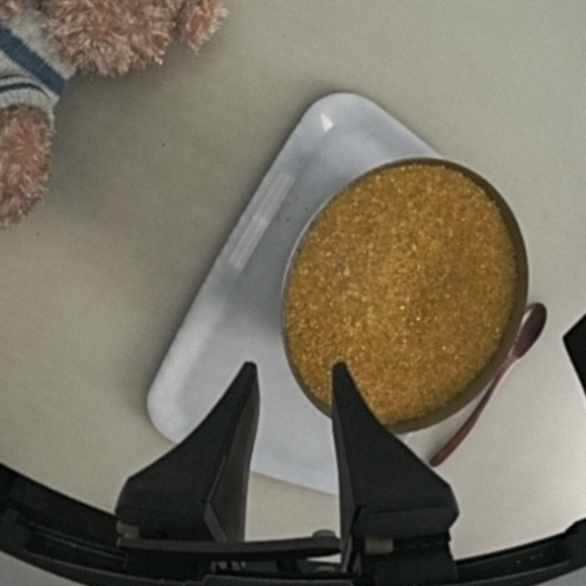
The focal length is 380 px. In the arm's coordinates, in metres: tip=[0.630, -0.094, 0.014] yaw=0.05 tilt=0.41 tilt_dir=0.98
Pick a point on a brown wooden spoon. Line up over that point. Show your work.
Brown wooden spoon: at (539, 322)
Where the gripper would land: (259, 302)
Error right in the picture ~ 0.250 m
Error up in the picture ~ -0.039 m
Picture right, in the arm's axes = (cos(yaw), sin(yaw)) = (cos(0.05), sin(0.05)) = (0.999, 0.050)
Picture up, in the arm's axes = (-sin(yaw), cos(yaw)) = (-0.050, 0.999)
Move = error right * picture right + error up * picture up = 0.250 * (0.999, 0.050) + (-0.039) * (-0.050, 0.999) = (0.252, -0.026) m
Goal = tip + move = (0.630, -0.094) + (0.252, -0.026) = (0.882, -0.120) m
Distance to move = sqrt(0.252**2 + (-0.026)**2) = 0.253 m
Lined up before the move (within 0.02 m)? 0.253 >= 0.02, so no
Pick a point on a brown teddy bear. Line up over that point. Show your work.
Brown teddy bear: at (22, 24)
Where the gripper would land: (259, 302)
Error right in the picture ~ -0.123 m
Error up in the picture ~ 0.157 m
Picture right, in the arm's axes = (cos(yaw), sin(yaw)) = (cos(0.05), sin(0.05)) = (0.999, 0.050)
Picture up, in the arm's axes = (-sin(yaw), cos(yaw)) = (-0.050, 0.999)
Move = error right * picture right + error up * picture up = -0.123 * (0.999, 0.050) + 0.157 * (-0.050, 0.999) = (-0.131, 0.151) m
Goal = tip + move = (0.630, -0.094) + (-0.131, 0.151) = (0.499, 0.057) m
Distance to move = sqrt((-0.131)**2 + 0.151**2) = 0.200 m
Lined up before the move (within 0.02 m)? 0.200 >= 0.02, so no
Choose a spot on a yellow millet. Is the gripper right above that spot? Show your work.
Yellow millet: at (376, 282)
Where the gripper would land: (259, 302)
Error right in the picture ~ 0.049 m
Error up in the picture ~ 0.025 m
Picture right, in the arm's axes = (cos(yaw), sin(yaw)) = (cos(0.05), sin(0.05)) = (0.999, 0.050)
Picture up, in the arm's axes = (-sin(yaw), cos(yaw)) = (-0.050, 0.999)
Move = error right * picture right + error up * picture up = 0.049 * (0.999, 0.050) + 0.025 * (-0.050, 0.999) = (0.048, 0.027) m
Goal = tip + move = (0.630, -0.094) + (0.048, 0.027) = (0.678, -0.067) m
Distance to move = sqrt(0.048**2 + 0.027**2) = 0.055 m
Lined up (within 0.02 m)? 0.055 >= 0.02, so no
